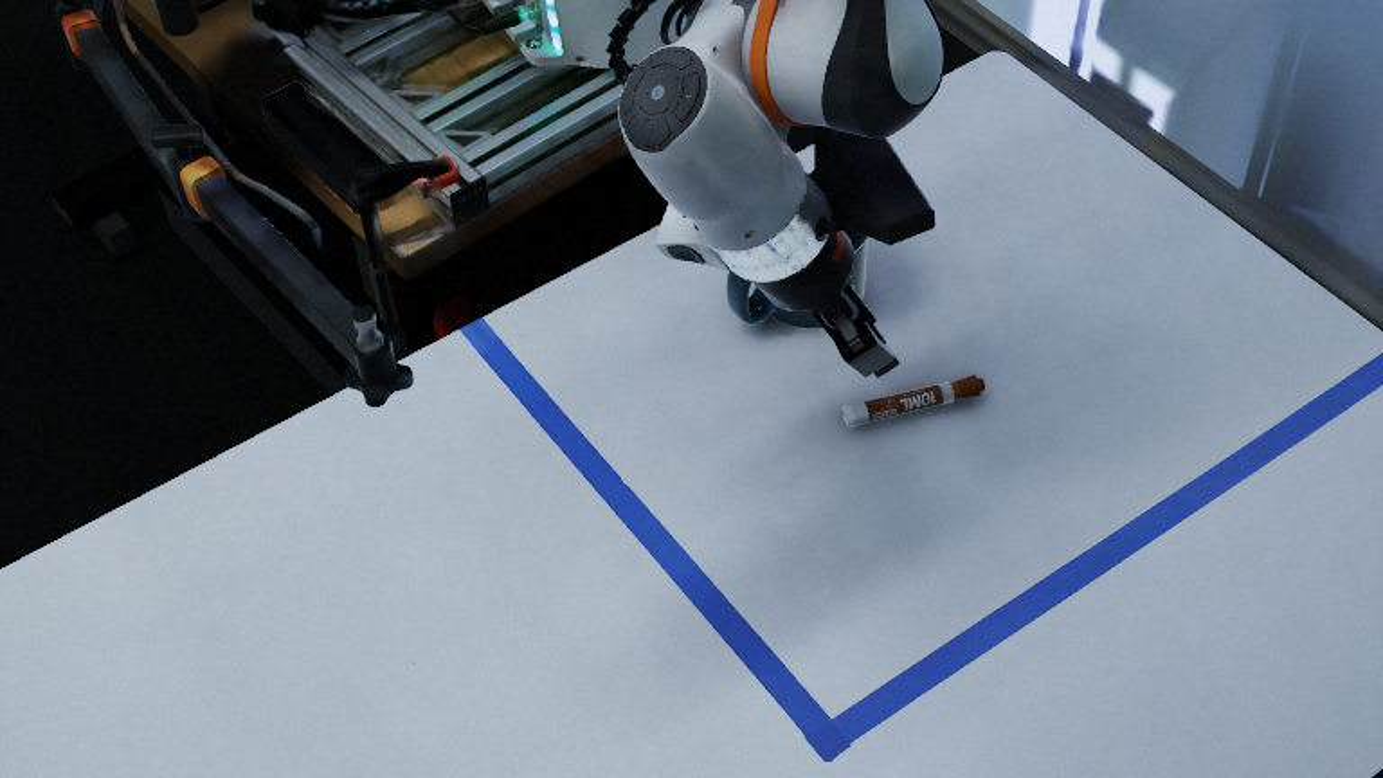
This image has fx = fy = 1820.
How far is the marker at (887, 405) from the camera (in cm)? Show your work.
Actual size ≈ 9.3 cm
Opposite edges: (842, 417), (952, 390)
Size in pixels = sqrt((952 - 842)^2 + (417 - 390)^2) = 113 px
Depth = focal length * actual size / size in pixels = 1820 * 9.3 / 113 = 149.8 cm
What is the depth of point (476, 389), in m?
1.534
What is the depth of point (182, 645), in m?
1.377
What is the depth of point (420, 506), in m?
1.455
